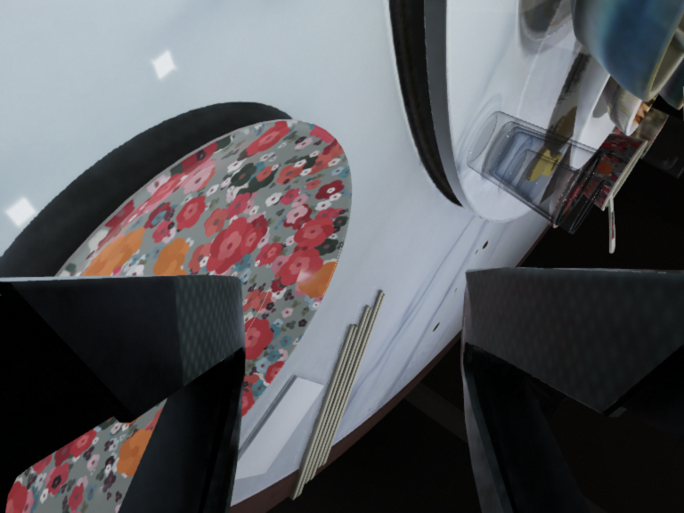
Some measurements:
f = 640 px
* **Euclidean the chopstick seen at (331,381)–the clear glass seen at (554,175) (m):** 0.277
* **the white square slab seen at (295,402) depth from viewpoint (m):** 0.512
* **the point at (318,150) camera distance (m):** 0.279
